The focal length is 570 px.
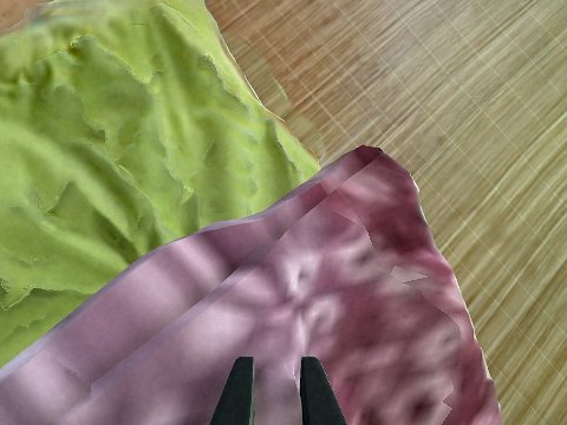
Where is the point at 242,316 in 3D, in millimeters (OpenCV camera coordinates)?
(-9, 22, 121)

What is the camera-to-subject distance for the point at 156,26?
48.5 centimetres

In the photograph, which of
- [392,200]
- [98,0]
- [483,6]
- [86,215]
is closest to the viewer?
[392,200]

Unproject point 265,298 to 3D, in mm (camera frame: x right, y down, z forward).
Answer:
(-4, 19, 126)

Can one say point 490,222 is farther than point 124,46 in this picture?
Yes

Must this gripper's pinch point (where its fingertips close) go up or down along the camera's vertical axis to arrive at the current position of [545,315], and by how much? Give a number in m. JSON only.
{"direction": "down", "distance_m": 0.088}

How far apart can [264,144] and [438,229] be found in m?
0.260

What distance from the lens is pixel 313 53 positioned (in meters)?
0.669

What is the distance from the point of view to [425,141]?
0.691 metres

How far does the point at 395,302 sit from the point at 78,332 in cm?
8.2

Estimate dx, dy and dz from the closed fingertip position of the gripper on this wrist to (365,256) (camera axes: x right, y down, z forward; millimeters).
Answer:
(24, -20, 43)

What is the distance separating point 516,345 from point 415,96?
0.314 m

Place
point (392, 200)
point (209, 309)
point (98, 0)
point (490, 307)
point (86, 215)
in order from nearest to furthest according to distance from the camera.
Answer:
1. point (209, 309)
2. point (392, 200)
3. point (86, 215)
4. point (98, 0)
5. point (490, 307)

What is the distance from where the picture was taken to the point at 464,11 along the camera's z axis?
75.0 centimetres

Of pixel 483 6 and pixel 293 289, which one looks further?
pixel 483 6

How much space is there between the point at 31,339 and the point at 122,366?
376 millimetres

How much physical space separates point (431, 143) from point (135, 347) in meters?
0.614

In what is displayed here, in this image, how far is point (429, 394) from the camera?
0.155m

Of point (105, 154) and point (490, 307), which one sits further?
point (490, 307)

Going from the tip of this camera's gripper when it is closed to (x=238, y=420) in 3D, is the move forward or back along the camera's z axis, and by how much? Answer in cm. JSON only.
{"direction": "back", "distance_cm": 2.3}

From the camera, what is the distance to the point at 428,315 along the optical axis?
15.7 cm

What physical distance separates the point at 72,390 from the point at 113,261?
37.1 cm

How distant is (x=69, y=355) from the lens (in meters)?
0.121

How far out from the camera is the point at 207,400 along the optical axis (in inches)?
4.46

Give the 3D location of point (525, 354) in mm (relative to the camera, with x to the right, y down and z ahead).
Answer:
(273, 161, 653)

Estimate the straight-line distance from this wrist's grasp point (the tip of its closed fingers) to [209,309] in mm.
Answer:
19

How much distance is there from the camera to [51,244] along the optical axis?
0.459 metres
